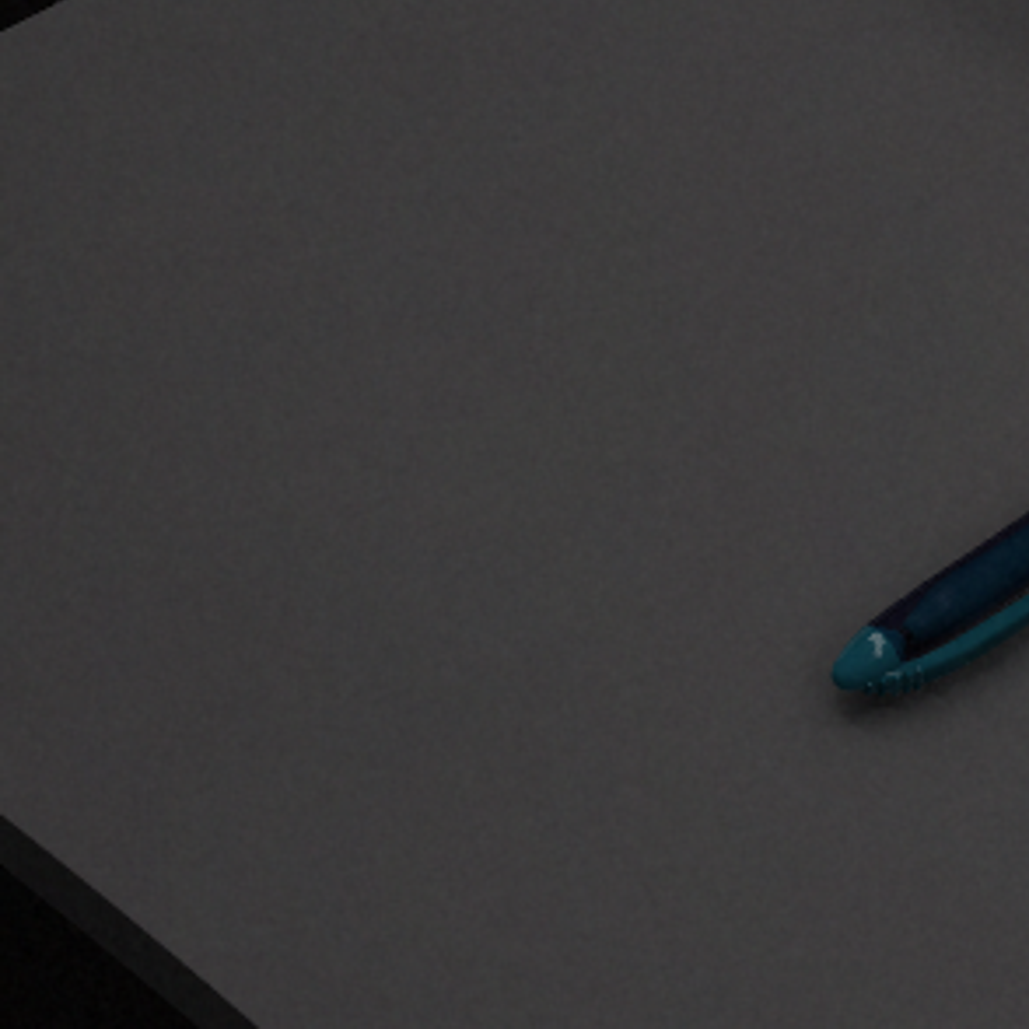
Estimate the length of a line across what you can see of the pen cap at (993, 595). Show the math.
Real size ≈ 1.6 cm
Edge pixels: (966, 555), (1018, 632)
Size in pixels = √((1018 − 966)² + (632 − 555)²) = 93 px
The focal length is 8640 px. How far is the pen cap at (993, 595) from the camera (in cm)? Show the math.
Depth = focal length × real size / size in pixels = 8640 × 1.6 / 93 = 148.6 cm
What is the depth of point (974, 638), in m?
1.489
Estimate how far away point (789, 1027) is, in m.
1.432
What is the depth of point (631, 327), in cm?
156.8
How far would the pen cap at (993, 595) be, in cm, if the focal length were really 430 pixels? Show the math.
Depth = focal length × real size / size in pixels = 430 × 1.6 / 93 = 7.4 cm
